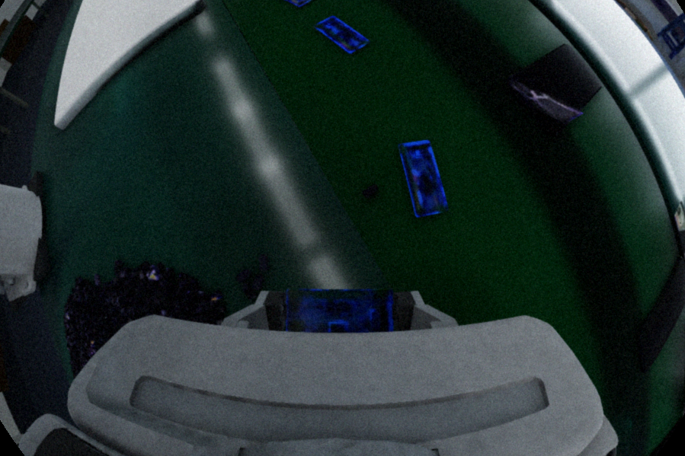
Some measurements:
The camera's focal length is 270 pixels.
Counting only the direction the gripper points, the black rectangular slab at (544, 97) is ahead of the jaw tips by 4.0 in.
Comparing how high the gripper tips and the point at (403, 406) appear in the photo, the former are higher.
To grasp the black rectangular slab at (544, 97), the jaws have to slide right.
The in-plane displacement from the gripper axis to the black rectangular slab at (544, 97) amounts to 8.5 in to the right and 6.0 in up.
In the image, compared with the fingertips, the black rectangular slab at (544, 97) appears higher.
